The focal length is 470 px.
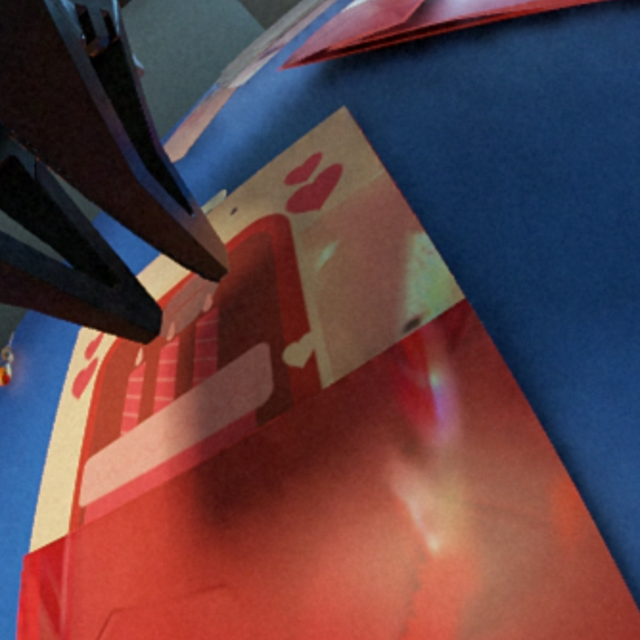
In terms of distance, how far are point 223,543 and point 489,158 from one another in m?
0.113

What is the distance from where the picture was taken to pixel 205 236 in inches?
4.21

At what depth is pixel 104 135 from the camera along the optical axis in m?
0.071

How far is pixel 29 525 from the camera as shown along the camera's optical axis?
0.173 m

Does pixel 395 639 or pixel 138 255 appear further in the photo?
pixel 138 255

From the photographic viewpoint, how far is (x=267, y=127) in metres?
0.253

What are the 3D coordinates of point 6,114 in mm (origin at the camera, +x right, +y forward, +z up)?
(-52, 60, 31)

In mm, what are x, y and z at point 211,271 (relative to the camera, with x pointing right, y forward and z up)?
(-25, 107, 11)

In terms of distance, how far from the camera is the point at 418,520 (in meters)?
0.070

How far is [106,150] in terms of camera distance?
0.241ft

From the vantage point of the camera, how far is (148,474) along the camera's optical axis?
0.129 meters

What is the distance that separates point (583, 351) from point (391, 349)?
0.122 ft

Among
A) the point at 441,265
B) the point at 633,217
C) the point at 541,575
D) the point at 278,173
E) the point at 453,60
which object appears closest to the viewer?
the point at 541,575

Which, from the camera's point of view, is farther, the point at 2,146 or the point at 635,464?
the point at 2,146

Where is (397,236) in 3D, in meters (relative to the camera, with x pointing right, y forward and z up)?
(0.019, 0.116, 0.021)

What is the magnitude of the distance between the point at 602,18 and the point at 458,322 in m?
0.122

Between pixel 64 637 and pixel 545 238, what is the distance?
0.173 metres

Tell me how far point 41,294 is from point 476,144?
0.116 meters

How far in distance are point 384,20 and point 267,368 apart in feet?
0.561

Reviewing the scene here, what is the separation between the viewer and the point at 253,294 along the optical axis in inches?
5.72

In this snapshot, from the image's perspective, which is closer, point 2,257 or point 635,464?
point 635,464

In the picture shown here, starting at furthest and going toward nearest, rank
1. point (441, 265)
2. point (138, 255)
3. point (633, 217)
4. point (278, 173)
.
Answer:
point (138, 255) > point (278, 173) > point (441, 265) > point (633, 217)

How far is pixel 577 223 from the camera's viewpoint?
3.30 inches
